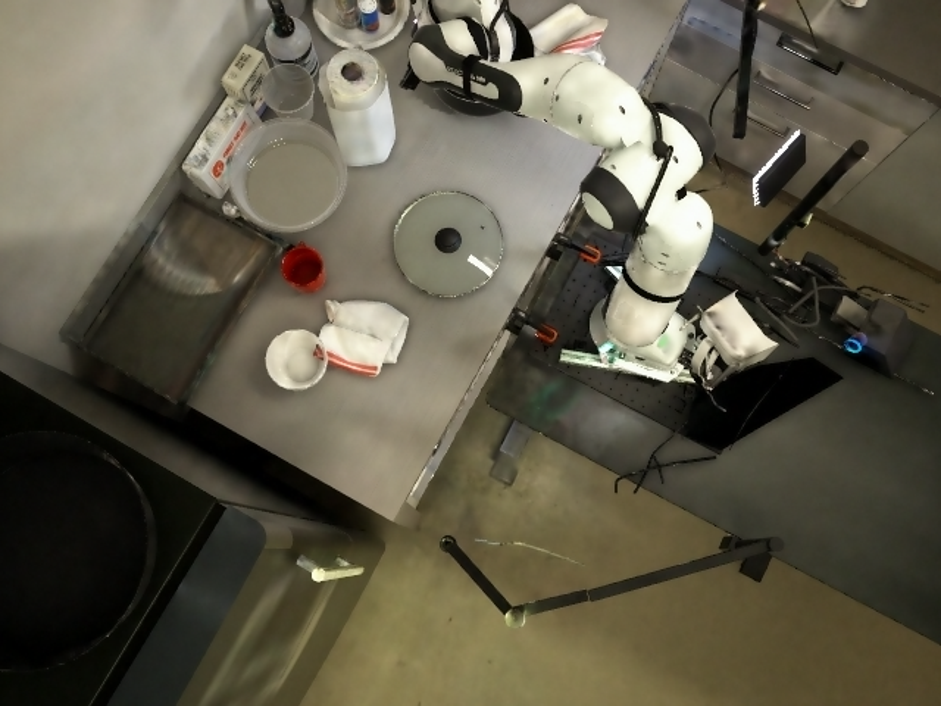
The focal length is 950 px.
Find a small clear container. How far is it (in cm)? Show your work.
Position in the image: (287, 94)
Opposite edges: (285, 117), (289, 63)
Apparent size = √((289 - 285)² + (117 - 63)²) = 54 px
Physical size ≈ 12.3 cm
Distance = focal length × physical size / apparent size = 950 × 12.3 / 54 = 216.4 cm
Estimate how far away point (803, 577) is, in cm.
289.1
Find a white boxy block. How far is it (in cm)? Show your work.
Position in the image: (744, 350)
Opposite edges: (692, 359), (754, 322)
Apparent size = √((754 - 692)² + (359 - 322)²) = 72 px
Physical size ≈ 14.0 cm
Distance = focal length × physical size / apparent size = 950 × 14.0 / 72 = 184.7 cm
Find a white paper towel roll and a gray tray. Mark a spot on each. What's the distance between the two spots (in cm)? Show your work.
White paper towel roll: pixel (363, 130), depth ≈ 199.0 cm
Gray tray: pixel (162, 309), depth ≈ 209.7 cm
Difference across the image ≈ 58.9 cm
Depth difference = 209.7 - 199.0 = 10.7 cm
Total distance = √(difference across the image² + depth difference²) = √(58.9² + 10.7²) = 59.9 cm
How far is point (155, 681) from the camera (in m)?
1.158
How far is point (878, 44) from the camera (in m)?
2.247
